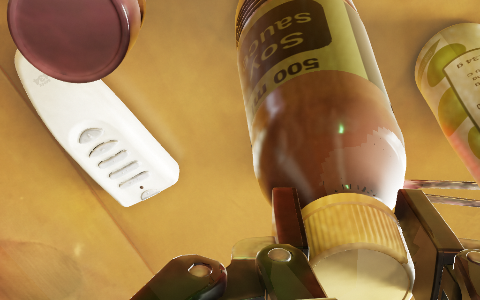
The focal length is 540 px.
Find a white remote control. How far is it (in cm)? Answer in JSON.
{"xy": [84, 132], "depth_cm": 34.8}
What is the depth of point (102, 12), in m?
0.21
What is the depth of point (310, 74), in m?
0.20
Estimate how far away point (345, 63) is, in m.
0.20
